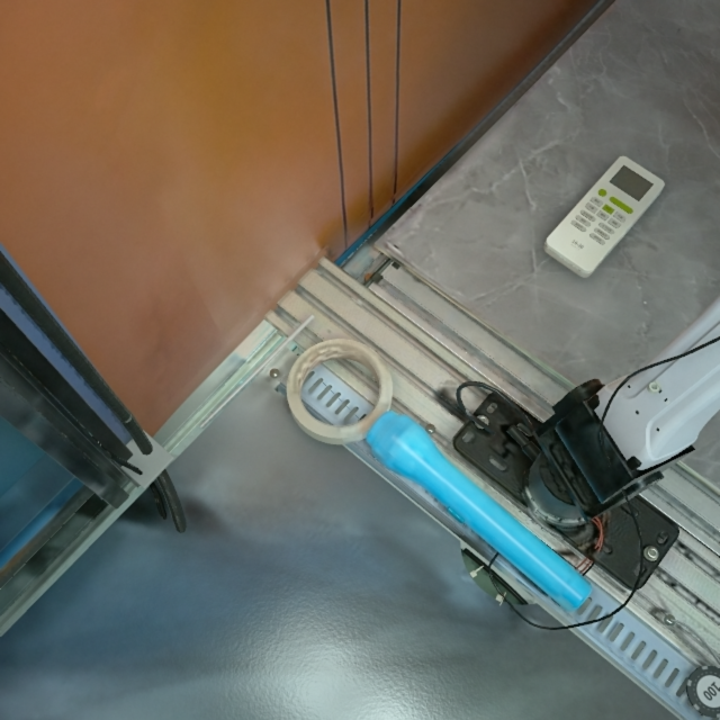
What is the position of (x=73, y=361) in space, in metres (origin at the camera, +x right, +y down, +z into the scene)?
(-0.190, 0.001, 0.572)

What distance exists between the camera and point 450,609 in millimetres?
733

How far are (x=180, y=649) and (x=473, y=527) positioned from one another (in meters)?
0.265

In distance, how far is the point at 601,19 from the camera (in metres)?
0.982

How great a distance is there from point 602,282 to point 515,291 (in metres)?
0.086

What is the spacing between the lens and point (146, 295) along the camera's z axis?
643 mm

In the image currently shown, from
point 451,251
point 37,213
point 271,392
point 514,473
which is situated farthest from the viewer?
point 451,251

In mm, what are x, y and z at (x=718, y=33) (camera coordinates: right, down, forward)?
(402, -367, 970)

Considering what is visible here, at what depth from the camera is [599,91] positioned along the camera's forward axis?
3.095ft

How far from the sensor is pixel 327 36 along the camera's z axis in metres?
0.618

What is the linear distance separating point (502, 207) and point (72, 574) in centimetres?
54.2

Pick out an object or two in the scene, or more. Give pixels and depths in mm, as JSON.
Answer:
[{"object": "light blue cylinder", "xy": [405, 440], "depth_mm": 740}]

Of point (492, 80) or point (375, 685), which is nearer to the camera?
point (375, 685)

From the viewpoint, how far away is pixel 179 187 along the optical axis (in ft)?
1.941

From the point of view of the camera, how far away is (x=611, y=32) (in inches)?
38.36

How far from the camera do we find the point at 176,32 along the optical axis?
0.492 m

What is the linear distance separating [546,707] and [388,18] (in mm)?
561

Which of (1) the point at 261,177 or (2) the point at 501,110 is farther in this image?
(2) the point at 501,110
